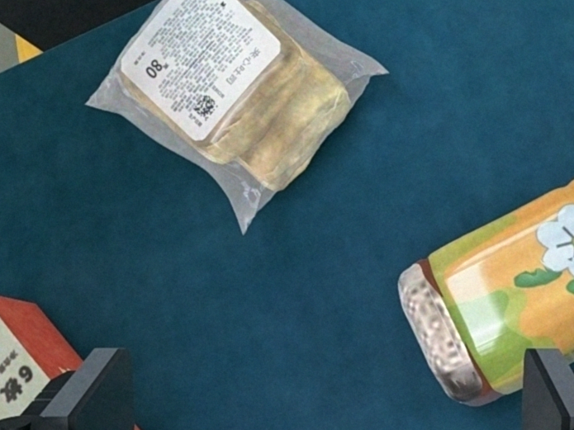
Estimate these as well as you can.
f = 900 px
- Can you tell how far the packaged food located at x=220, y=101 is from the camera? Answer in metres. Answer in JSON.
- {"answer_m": 0.426}
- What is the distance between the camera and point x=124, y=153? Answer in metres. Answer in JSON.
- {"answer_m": 0.500}
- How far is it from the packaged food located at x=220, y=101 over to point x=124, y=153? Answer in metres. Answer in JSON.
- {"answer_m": 0.095}
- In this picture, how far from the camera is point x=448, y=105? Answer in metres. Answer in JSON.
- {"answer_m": 0.436}
